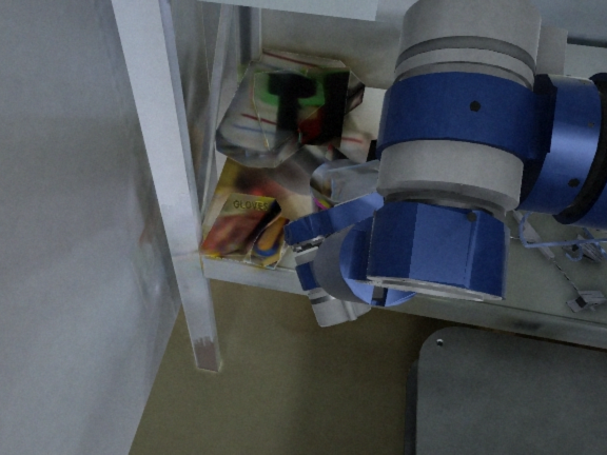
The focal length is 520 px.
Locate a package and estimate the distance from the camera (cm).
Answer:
(296, 96), 98.7 cm

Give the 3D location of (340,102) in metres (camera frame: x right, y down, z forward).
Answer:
(0.069, -0.233, 0.983)

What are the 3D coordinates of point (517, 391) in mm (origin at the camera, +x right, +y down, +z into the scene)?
(319, 244, 802)

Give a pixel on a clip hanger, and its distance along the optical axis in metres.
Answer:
[585, 300], 0.778 metres

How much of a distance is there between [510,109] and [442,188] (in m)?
0.05

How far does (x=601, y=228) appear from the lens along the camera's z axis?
28.7cm

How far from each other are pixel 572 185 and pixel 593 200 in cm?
1.4

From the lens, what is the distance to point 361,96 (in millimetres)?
1048

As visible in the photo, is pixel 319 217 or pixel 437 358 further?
pixel 437 358

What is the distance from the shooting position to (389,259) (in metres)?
0.26

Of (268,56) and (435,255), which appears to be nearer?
(435,255)

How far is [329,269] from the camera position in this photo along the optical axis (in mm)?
417

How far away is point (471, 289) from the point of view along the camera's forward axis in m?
0.25

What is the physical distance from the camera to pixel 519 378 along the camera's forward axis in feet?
2.67

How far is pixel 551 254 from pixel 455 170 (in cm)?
66.4

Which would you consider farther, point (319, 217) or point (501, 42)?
point (319, 217)

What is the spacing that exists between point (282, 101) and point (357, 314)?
53.3 centimetres

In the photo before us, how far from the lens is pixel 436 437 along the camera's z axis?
2.462 ft

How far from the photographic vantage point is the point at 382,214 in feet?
0.91
